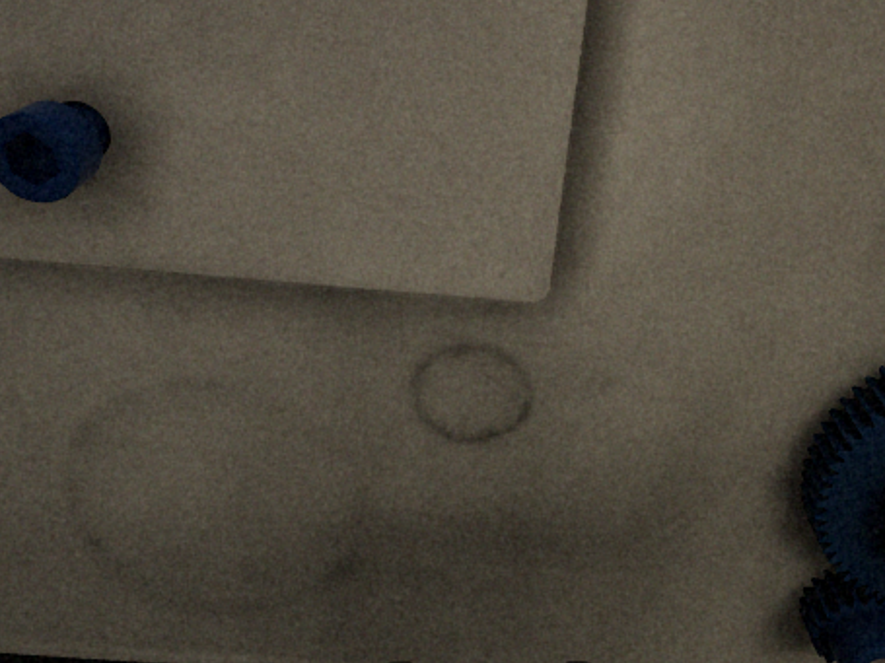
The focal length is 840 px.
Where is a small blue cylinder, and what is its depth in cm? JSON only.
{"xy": [67, 144], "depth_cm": 11.4}
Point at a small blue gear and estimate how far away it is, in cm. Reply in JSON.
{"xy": [860, 638], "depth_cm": 17.4}
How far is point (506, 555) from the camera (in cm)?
18.6
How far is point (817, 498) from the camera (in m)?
0.17
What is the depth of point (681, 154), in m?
0.14
